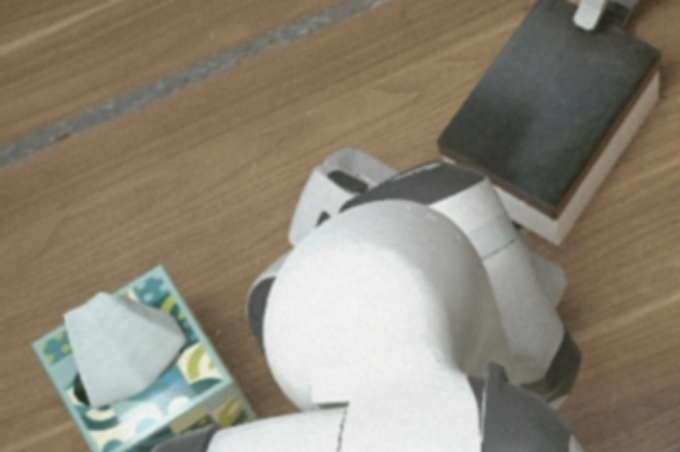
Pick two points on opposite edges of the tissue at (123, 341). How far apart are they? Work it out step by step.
Actual size: about 8.2 cm
Opposite edges: (76, 360), (177, 321)
Size in pixels = sqrt((177 - 76)^2 + (360 - 321)^2) = 108 px
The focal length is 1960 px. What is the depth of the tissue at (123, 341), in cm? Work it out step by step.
Distance from the camera = focal length * actual size / size in pixels = 1960 * 8.2 / 108 = 148.8 cm
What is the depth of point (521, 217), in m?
1.58
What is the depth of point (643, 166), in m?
1.61
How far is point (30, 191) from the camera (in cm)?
164.5
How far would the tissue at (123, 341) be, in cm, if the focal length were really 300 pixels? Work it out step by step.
Distance from the camera = focal length * actual size / size in pixels = 300 * 8.2 / 108 = 22.8 cm
